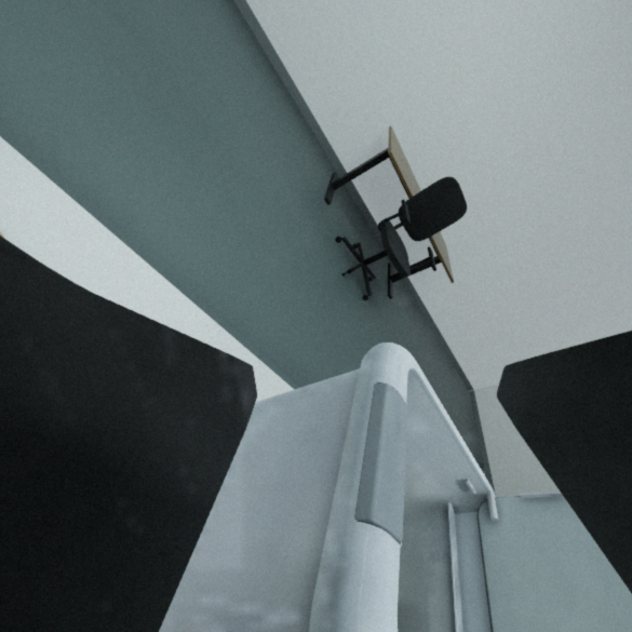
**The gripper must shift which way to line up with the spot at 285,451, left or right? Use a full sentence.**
To center on the spot at 285,451, the arm must translate left.

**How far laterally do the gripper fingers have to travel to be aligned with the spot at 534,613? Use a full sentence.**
In the left-right direction, the spot at 534,613 is displaced from the claw by 128 mm to the right.

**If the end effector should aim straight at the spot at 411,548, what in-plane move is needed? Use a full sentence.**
To line the gripper up with the spot at 411,548, it should move 56 mm to the right and 283 mm down.

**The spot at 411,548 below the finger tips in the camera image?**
Yes.

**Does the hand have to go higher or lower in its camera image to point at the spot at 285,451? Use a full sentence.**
In the gripper's camera frame, the direction toward the spot at 285,451 is down.

